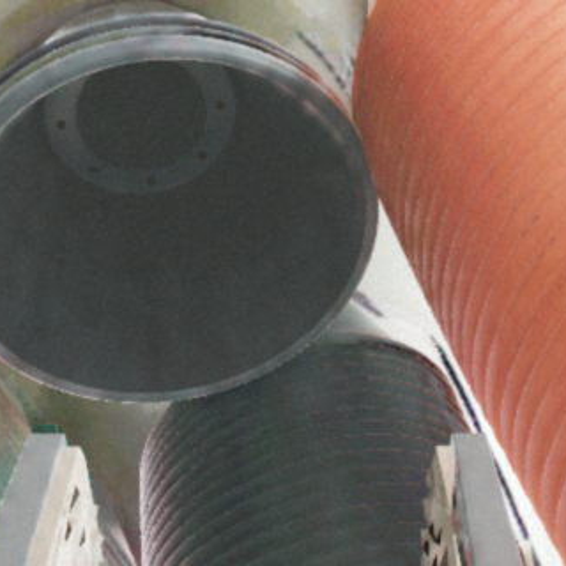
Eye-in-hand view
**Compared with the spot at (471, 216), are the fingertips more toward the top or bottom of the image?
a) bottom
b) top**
a)

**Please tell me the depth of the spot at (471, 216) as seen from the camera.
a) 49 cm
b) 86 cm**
a)

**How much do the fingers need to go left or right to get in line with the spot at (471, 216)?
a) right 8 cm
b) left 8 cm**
a)

